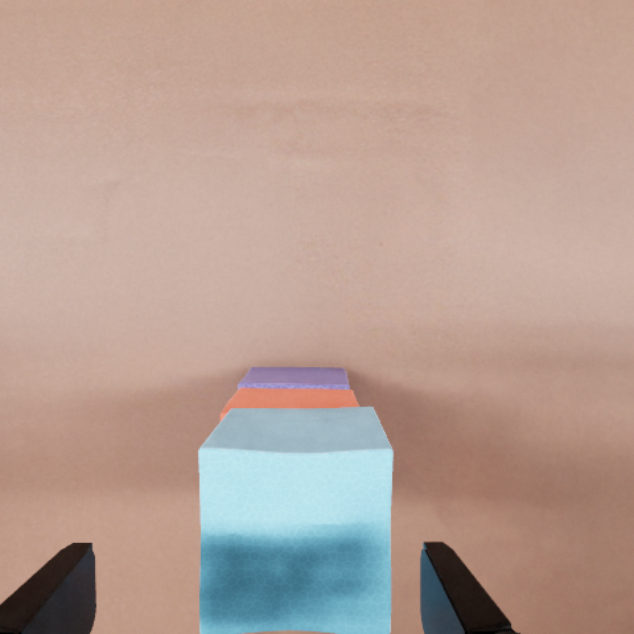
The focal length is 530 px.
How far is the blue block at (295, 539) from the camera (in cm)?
17.9
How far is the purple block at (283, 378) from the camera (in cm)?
30.1
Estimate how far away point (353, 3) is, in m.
0.329
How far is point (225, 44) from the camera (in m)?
0.334
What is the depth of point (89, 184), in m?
0.341
